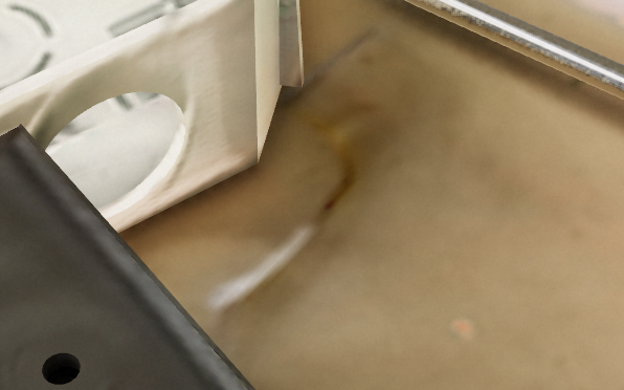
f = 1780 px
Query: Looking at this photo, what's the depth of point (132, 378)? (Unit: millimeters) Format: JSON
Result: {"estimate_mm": 181}
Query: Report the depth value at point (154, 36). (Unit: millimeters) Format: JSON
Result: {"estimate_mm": 229}
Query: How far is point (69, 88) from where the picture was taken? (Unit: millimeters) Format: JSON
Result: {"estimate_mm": 226}
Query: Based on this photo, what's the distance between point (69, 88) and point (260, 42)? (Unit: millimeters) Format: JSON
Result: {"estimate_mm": 31}
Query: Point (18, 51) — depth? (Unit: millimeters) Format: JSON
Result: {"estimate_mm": 275}
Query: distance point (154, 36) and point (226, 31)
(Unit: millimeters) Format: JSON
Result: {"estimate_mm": 12}
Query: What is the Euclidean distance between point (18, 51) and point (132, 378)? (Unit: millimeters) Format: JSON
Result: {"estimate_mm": 106}
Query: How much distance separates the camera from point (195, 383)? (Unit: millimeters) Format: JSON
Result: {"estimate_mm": 180}
